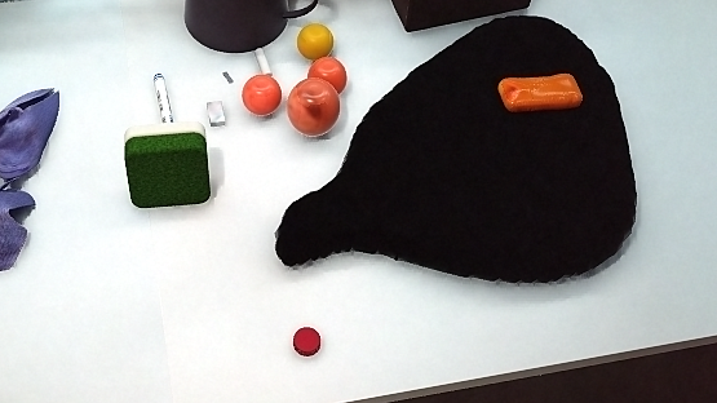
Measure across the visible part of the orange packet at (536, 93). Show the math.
Actual size ≈ 9.8 cm
Edges: (500, 96), (580, 90)
Size in pixels = √((580 - 500)² + (96 - 90)²) = 80 px
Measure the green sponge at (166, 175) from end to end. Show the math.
Actual size ≈ 11.0 cm
Edges: (163, 122), (169, 206)
Size in pixels = √((169 - 163)² + (206 - 122)²) = 84 px
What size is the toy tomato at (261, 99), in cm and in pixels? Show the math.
Actual size ≈ 5.4 cm
Edges: (261, 74), (261, 115)
Size in pixels = 115 - 74 = 41 px
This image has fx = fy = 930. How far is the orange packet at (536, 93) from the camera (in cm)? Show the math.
Distance = focal length · actual size / size in pixels = 930 · 9.8 / 80 = 113.9 cm
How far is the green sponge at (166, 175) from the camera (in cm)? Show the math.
Distance = focal length · actual size / size in pixels = 930 · 11.0 / 84 = 121.8 cm
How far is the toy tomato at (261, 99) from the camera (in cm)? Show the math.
Distance = focal length · actual size / size in pixels = 930 · 5.4 / 41 = 122.5 cm
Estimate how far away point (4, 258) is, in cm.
112.1
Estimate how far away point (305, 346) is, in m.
1.043
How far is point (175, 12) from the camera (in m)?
1.376
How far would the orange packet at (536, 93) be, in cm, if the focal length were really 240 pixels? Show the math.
Distance = focal length · actual size / size in pixels = 240 · 9.8 / 80 = 29.4 cm
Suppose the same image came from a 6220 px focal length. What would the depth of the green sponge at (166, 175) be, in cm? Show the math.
Distance = focal length · actual size / size in pixels = 6220 · 11.0 / 84 = 814.5 cm
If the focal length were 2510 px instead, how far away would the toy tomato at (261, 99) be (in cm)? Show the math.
Distance = focal length · actual size / size in pixels = 2510 · 5.4 / 41 = 330.6 cm
